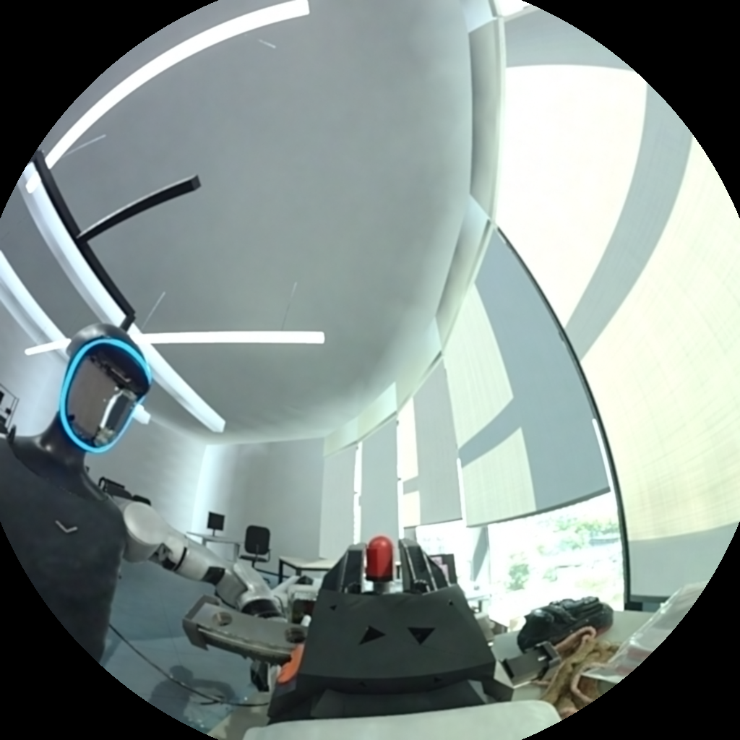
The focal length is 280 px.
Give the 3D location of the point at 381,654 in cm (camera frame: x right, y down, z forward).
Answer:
(0.2, 5.1, 3.1)

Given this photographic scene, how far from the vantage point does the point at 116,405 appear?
215 millimetres

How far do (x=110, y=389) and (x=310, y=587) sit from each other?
11.79 inches

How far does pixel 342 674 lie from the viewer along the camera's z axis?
2.6cm

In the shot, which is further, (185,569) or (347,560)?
(185,569)

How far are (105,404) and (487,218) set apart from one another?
2.016 m

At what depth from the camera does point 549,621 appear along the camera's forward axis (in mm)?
304

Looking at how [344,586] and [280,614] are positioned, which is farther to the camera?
[280,614]

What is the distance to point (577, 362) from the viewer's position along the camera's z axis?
88.0 cm

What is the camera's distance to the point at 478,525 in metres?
1.562

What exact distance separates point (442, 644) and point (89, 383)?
1.109 ft

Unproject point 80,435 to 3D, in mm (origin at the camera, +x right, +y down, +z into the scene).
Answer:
(-293, 66, 162)

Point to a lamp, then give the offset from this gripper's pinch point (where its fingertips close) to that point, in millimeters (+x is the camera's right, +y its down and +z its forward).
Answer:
(384, 553), offset (1, 0, -11)

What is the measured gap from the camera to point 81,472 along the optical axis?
172mm

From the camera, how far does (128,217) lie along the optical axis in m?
0.531

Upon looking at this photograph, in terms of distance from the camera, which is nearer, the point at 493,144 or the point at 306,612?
the point at 306,612

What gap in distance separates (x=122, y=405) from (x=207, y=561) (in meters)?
0.255

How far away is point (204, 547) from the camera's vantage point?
0.309m
